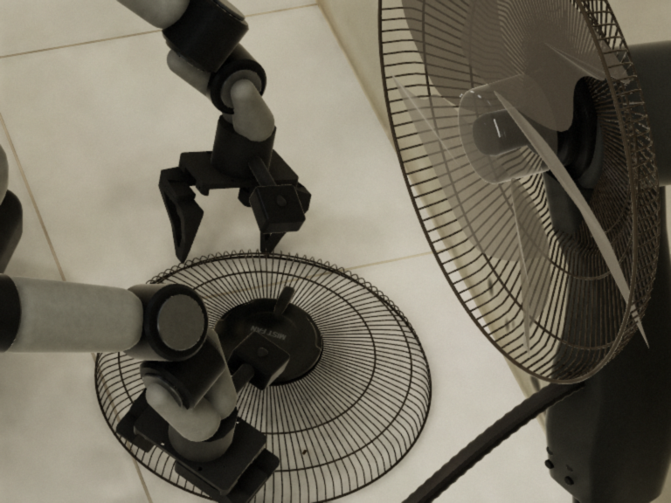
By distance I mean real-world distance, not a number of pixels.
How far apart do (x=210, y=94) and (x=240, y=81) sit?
31 millimetres

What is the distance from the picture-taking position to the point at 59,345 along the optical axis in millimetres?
2157

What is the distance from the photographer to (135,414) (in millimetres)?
2386

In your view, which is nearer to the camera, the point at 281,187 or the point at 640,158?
the point at 640,158

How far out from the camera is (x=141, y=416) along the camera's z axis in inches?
92.90

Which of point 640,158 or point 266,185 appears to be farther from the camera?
point 266,185

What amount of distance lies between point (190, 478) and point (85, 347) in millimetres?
237

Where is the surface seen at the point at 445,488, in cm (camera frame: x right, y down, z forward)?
(7.6, 16.5, 187.4)

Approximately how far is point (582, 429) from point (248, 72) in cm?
75.8

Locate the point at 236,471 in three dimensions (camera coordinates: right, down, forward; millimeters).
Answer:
(-86, 192, 2348)

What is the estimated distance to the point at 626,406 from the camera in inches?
71.94

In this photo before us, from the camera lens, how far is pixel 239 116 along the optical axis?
2.537m

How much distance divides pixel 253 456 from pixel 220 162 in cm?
34.9

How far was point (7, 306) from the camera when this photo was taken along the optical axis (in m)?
2.114

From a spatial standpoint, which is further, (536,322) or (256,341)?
(256,341)

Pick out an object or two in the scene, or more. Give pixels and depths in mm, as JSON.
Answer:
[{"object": "black stand fan", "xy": [555, 127], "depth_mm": 1622}]

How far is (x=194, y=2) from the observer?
8.146 ft

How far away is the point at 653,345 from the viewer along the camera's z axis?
5.906 feet
